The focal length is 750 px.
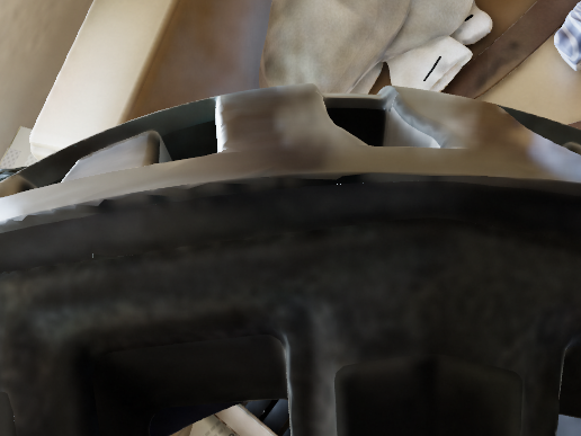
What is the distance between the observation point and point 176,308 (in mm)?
84

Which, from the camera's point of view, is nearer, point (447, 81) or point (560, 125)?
point (560, 125)

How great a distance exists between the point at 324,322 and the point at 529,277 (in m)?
0.02

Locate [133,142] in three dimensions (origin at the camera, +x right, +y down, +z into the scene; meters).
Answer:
(-0.033, -0.016, 0.157)

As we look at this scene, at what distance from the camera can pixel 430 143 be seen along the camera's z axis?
0.12 m

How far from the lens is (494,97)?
0.82m

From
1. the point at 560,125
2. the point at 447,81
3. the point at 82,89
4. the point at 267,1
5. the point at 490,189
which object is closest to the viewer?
the point at 490,189

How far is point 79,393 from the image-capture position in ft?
0.29

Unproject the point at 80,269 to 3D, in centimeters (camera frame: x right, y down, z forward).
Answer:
(-2.5, 0.6, 8.7)

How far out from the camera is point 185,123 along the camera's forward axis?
0.18 meters

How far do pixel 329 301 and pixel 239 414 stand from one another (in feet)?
1.70

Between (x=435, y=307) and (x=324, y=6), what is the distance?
29.88 inches

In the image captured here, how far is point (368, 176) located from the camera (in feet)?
0.26

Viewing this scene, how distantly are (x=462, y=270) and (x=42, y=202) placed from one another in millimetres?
51

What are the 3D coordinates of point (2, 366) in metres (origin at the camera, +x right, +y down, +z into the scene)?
(-0.035, 0.018, 0.089)

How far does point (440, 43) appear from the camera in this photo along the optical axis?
2.767 feet

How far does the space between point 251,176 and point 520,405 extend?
0.122 ft

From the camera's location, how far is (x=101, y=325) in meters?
0.09

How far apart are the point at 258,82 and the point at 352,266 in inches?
33.08

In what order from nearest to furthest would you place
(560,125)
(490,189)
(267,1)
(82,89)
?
(490,189) < (560,125) < (82,89) < (267,1)

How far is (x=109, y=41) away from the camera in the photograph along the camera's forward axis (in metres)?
0.73

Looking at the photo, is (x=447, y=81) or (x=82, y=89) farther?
(x=447, y=81)

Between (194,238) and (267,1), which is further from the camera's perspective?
(267,1)
